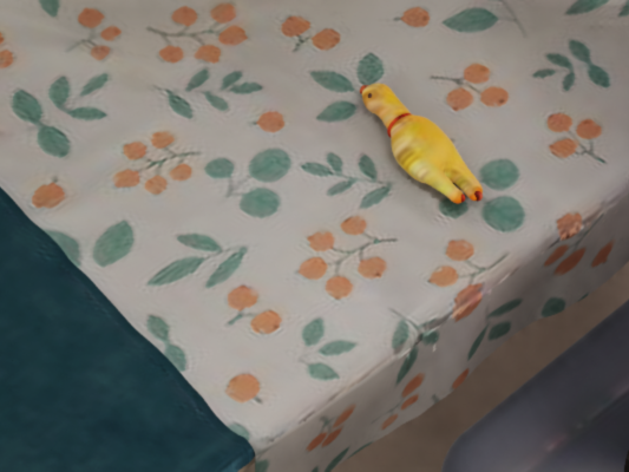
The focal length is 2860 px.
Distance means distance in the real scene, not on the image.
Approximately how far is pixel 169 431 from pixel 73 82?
0.35m

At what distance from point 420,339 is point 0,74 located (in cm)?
42.1

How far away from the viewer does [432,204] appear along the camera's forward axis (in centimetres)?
223.7

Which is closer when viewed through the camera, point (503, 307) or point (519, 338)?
point (503, 307)

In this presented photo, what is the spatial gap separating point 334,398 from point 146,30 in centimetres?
39.2

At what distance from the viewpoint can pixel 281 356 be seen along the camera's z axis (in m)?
2.15

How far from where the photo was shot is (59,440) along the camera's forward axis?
6.890 ft

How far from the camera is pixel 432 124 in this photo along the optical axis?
7.350 feet

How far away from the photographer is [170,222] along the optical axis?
2.22 meters

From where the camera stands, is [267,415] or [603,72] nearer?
[267,415]

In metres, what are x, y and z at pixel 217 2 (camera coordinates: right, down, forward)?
(-0.080, -0.193, 2.365)

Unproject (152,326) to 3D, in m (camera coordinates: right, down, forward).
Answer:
(-0.122, 0.068, 2.162)

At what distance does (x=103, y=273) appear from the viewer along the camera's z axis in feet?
7.19

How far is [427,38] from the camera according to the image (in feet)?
7.69

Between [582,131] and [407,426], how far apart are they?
2.297ft

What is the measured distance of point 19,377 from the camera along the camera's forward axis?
2135mm
